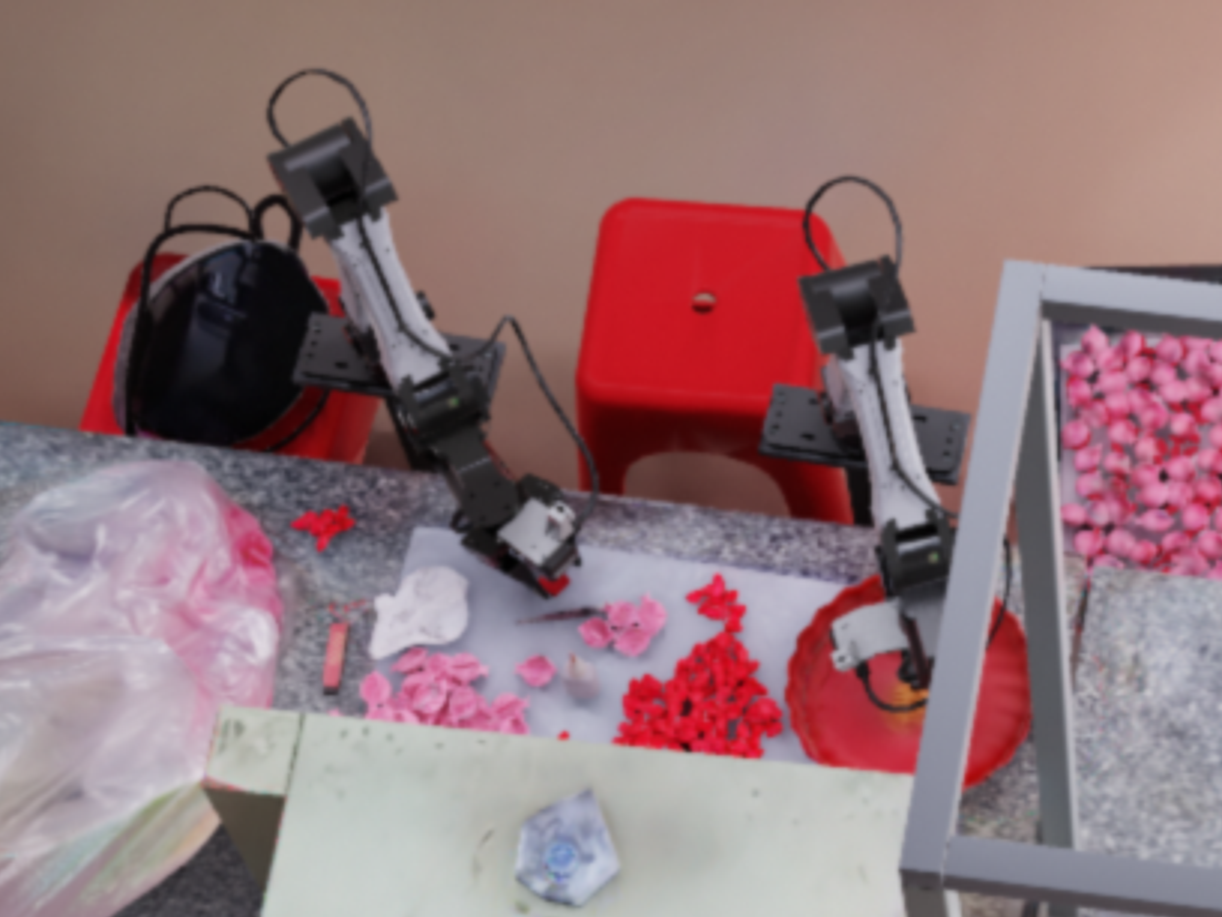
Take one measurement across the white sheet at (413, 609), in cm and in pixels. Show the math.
Actual size ≈ 8.9 cm
Opposite edges: (377, 618), (463, 598)
Size in the image = √((463 − 377)² + (618 − 598)²) = 88 px
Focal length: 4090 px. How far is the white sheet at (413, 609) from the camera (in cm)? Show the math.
Depth = focal length × actual size / size in the image = 4090 × 8.9 / 88 = 413.6 cm
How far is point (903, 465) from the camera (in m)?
3.84
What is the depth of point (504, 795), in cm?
378.3
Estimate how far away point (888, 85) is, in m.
5.27
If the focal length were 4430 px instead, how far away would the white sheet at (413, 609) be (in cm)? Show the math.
Depth = focal length × actual size / size in the image = 4430 × 8.9 / 88 = 448.0 cm
